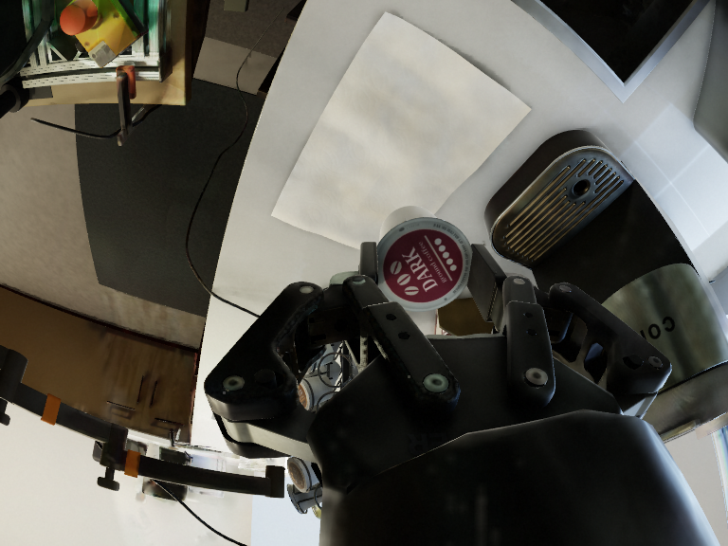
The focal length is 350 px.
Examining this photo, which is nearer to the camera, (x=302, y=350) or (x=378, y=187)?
(x=302, y=350)

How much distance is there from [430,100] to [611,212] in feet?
0.873

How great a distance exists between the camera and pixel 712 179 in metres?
0.360

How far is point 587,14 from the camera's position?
339mm

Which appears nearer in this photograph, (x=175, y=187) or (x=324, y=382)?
(x=324, y=382)

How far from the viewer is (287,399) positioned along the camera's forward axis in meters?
0.079

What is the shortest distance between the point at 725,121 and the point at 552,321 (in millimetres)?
417

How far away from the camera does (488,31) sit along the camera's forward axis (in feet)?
0.844

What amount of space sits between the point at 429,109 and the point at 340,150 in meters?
0.104

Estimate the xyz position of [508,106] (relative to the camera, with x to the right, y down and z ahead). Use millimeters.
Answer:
(150, -173, 318)

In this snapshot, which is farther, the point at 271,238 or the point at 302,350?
the point at 271,238

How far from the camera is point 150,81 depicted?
0.397m

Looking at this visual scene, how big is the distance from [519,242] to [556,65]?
0.733 ft

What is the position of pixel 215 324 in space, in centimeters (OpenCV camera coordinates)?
(-29.7, 10.4, 66.0)

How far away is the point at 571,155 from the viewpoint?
0.318 m

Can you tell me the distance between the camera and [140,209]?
1.495 metres

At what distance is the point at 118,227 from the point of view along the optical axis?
1578 mm
